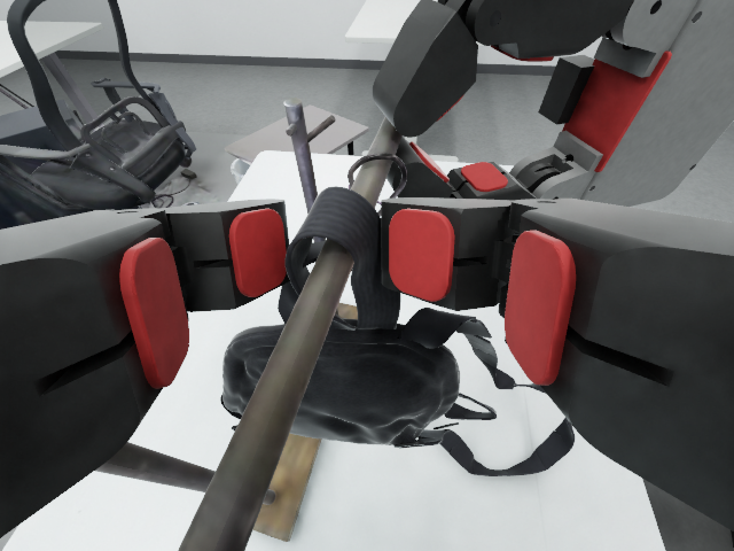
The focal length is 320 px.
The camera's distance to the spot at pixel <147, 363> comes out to 70mm.
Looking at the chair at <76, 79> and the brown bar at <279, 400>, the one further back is the chair.
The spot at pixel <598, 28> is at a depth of 166mm.
